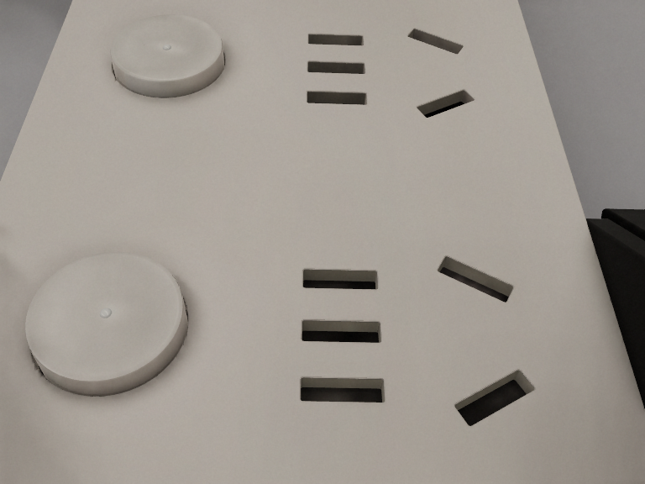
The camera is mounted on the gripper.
What depth does the camera see the spot at pixel (162,377) at?
(a) 31.4 cm
(b) 14.3 cm
(c) 3.0 cm
(d) 6.5 cm
-> d
Where along the depth axis is the spot at pixel (349,17), counting from the camera?
(a) 10.3 cm
(b) 6.5 cm
-> a
Camera-to-spot at pixel (405,241) range?
(a) 7.7 cm
(b) 11.5 cm
-> a
What's the depth of the spot at pixel (183,402) in this frame?
(a) 38.8 cm
(b) 21.2 cm
(c) 11.6 cm
(d) 6.4 cm
-> d
What distance separates the spot at pixel (432,308) from the camera?
(a) 7.1 cm
(b) 13.0 cm
-> a
Report the depth value at the spot at pixel (134,418).
(a) 12.3 cm
(b) 6.3 cm
-> b
